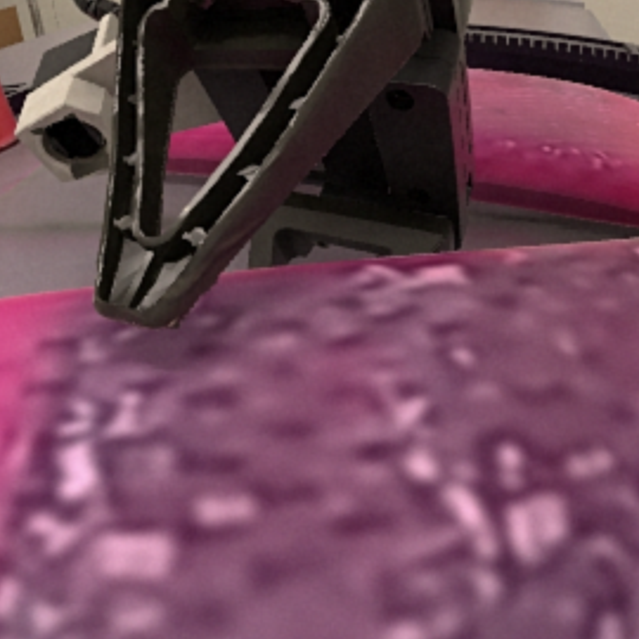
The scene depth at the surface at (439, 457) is 3.1 in.
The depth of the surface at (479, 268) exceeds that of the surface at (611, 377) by 0.9 in.
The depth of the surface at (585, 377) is 3.5 in.
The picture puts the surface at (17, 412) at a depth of 3.4 in.
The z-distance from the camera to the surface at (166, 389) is 3.6 in.
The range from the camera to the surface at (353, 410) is 3.4 in.
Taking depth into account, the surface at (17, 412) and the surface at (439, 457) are 2.7 in apart.
